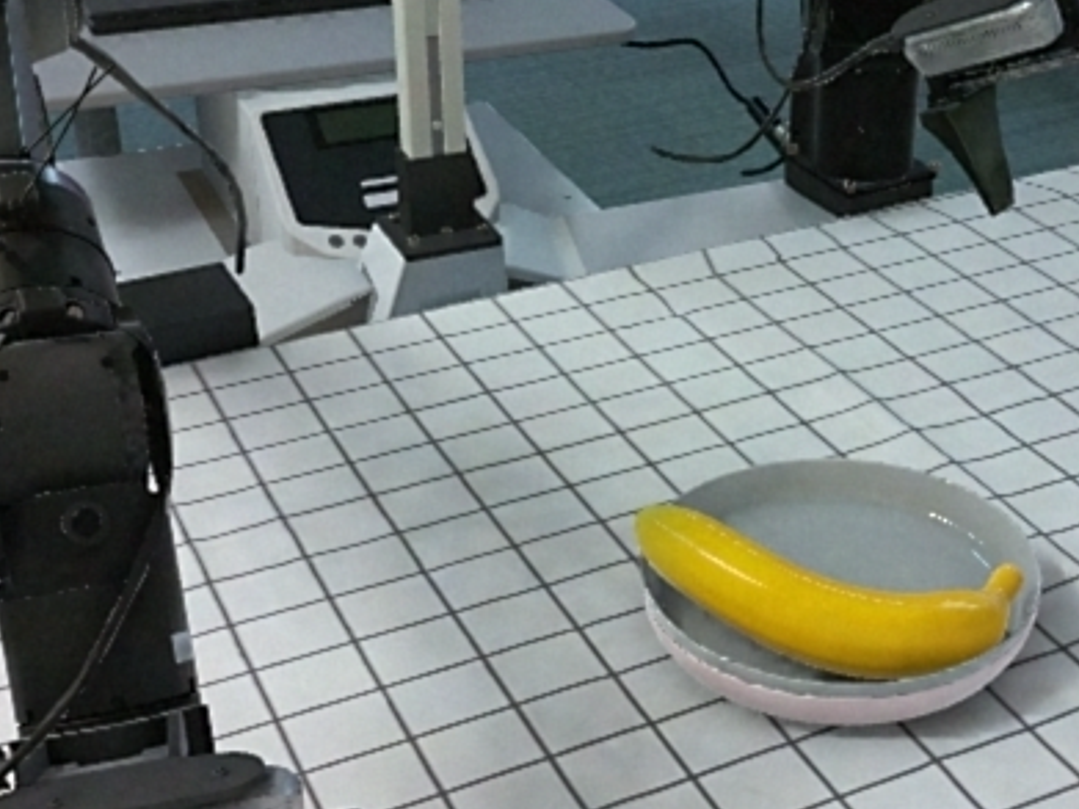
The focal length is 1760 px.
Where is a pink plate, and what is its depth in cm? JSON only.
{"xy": [939, 699], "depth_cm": 75.5}
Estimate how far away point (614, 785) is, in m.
0.729
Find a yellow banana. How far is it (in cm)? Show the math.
Pixel: (727, 559)
Opposite edges: (656, 572), (1004, 632)
Apparent size = √((1004 − 656)² + (632 − 572)²) = 353 px
Physical size ≈ 15.7 cm
Distance from the camera = focal length × physical size / apparent size = 1760 × 15.7 / 353 = 78.3 cm
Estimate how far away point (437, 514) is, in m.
0.907
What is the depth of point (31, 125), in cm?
62.5
